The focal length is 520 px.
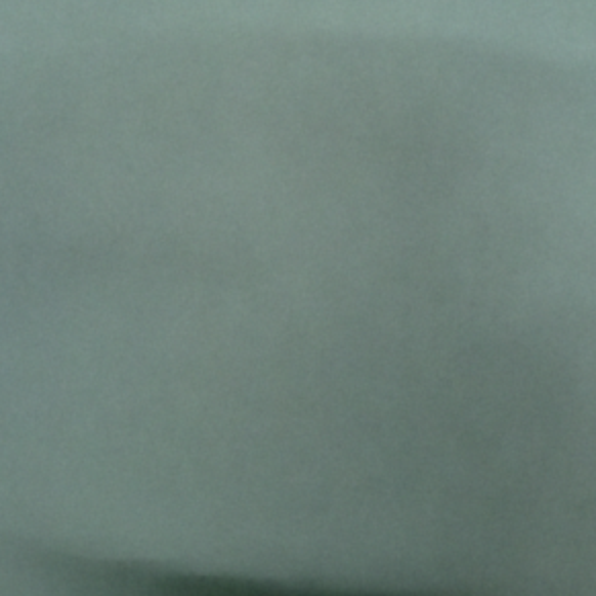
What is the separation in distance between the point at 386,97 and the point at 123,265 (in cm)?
4.5

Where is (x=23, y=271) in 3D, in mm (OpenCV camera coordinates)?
(-45, -5, 78)

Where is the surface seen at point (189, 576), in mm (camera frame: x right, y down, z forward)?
(-20, 46, 78)

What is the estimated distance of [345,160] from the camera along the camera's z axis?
0.236ft

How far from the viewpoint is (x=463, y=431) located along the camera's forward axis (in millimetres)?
72

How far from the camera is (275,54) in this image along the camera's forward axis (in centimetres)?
7.2

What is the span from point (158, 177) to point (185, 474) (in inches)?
1.76

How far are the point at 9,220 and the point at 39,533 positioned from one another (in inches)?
2.14

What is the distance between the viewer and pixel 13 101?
77mm

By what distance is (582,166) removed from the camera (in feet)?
0.223

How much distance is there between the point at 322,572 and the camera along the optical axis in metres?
0.076

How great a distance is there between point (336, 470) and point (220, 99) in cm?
5.7

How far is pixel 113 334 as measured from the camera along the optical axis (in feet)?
0.252

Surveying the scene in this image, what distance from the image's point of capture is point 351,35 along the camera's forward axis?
2.79 inches

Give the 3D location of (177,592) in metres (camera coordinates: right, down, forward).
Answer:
(-0.023, 0.050, 0.079)

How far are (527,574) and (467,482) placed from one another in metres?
0.022

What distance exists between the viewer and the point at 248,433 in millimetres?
75
